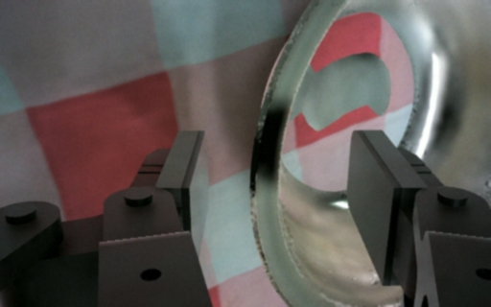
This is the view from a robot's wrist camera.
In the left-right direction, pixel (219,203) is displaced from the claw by 17 millimetres to the left.
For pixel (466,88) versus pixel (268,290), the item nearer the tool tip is pixel (268,290).
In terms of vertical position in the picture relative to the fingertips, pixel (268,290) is further down.
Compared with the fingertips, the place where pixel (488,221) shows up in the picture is lower.
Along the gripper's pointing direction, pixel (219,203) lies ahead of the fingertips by 35 millimetres.
